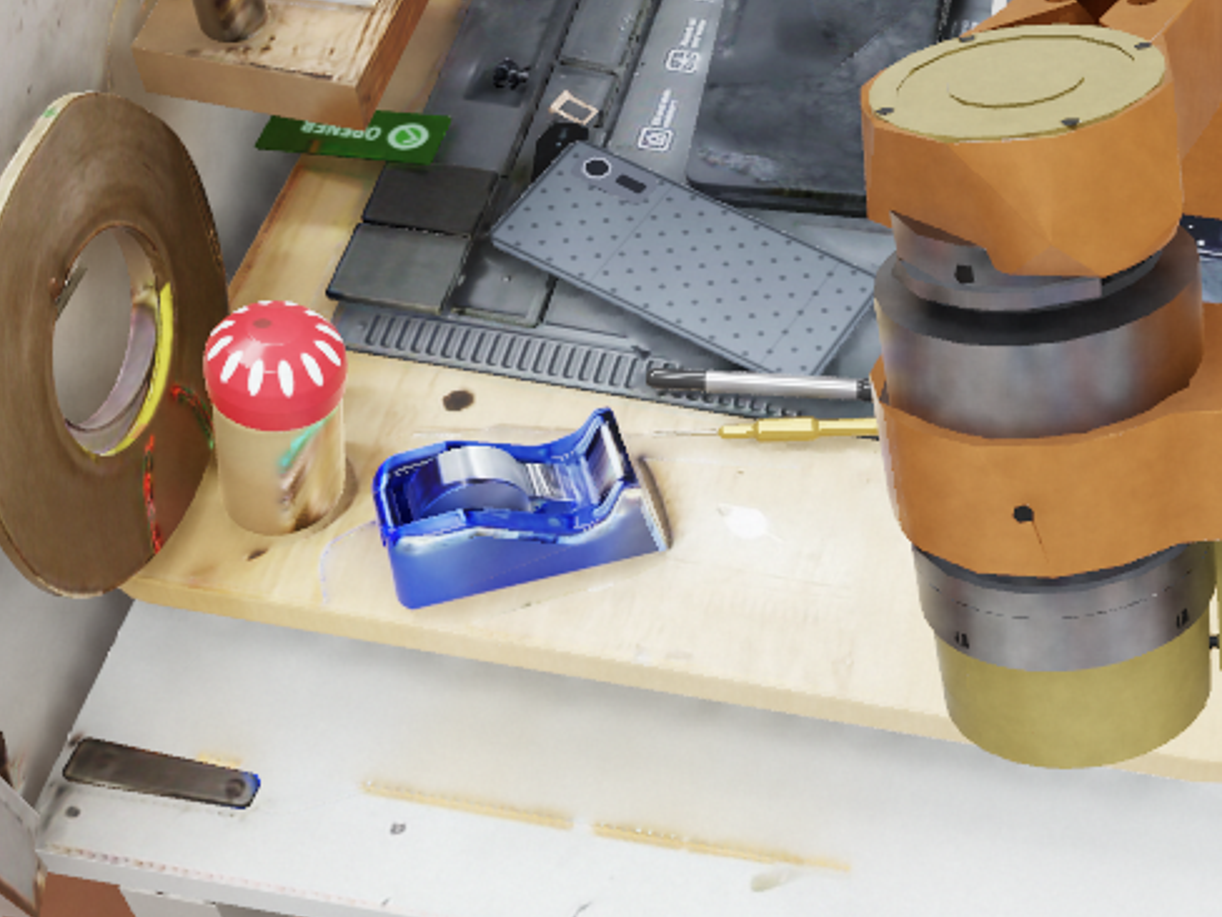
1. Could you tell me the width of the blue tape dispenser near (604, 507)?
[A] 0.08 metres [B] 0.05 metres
B
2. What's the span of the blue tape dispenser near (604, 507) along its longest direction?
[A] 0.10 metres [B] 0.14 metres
A
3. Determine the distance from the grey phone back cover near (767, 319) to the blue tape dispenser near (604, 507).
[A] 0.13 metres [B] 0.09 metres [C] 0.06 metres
A
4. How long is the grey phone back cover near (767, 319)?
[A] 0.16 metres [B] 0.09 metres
A
